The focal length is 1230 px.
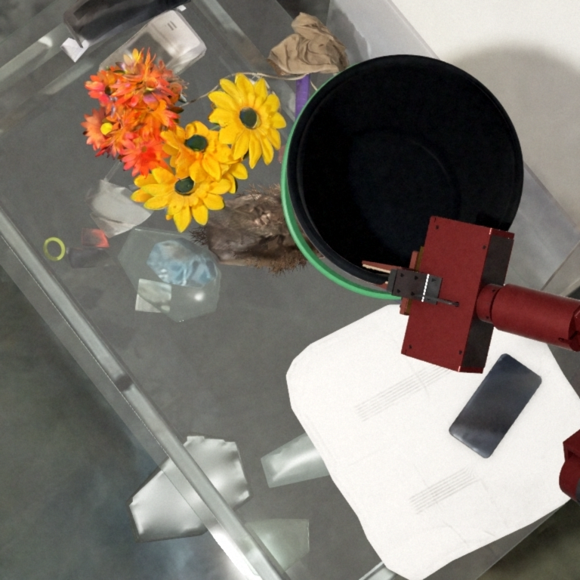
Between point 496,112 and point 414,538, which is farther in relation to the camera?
point 414,538

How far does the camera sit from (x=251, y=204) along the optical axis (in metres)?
1.820

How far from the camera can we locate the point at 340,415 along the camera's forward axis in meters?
1.806

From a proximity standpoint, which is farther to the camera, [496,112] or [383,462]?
[383,462]

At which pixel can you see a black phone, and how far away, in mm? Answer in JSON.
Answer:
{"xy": [505, 388], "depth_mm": 1796}

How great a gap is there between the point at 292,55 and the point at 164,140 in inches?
12.81

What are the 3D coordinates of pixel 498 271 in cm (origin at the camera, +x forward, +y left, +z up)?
(119.4, -20.3, 1.8)

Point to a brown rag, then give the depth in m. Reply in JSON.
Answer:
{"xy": [327, 52], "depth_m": 1.917}

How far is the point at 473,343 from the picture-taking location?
1.188 m

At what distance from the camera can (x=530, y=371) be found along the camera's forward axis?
70.86 inches

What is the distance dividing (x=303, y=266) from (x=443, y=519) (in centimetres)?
42.0

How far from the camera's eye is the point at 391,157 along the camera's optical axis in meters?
1.496

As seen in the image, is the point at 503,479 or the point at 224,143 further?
the point at 503,479

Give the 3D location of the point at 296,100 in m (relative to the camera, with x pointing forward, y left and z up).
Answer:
(1.892, -0.010, 0.292)

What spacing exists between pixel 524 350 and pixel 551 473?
18.2 centimetres

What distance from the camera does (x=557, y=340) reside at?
1.119m

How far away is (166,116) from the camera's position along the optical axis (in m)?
1.651

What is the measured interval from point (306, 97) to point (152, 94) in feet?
1.134

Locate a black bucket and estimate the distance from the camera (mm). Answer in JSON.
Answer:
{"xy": [404, 131], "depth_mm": 1491}

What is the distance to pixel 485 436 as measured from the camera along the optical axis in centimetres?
178.2
